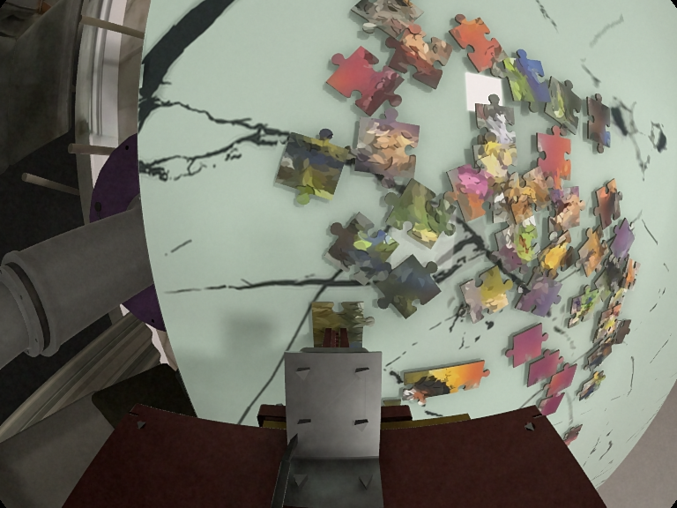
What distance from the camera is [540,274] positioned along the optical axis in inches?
6.47

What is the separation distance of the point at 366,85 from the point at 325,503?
177mm

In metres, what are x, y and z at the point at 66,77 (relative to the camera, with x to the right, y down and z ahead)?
(-0.639, -0.415, 0.364)

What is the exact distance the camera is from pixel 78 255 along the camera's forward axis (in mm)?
304

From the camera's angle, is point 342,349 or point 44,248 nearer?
point 342,349

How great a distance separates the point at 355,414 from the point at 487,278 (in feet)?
0.438

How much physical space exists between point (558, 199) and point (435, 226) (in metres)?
0.095

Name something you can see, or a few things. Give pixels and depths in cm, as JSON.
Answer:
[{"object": "orange yellow puzzle strip", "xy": [429, 377], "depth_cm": 18.8}]

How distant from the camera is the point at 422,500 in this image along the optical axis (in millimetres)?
56

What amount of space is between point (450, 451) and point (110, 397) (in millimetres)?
588

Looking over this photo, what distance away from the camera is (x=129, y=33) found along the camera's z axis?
0.570 m

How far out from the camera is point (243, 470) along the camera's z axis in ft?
0.216

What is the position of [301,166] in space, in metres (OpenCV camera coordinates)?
(-0.020, -0.047, 0.149)

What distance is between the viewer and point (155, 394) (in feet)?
1.510

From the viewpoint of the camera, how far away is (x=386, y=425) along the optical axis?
0.298 ft

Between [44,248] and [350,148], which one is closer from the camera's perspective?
[350,148]

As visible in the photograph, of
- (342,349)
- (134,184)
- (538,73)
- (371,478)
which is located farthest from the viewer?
(134,184)

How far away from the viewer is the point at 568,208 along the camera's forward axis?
0.153m
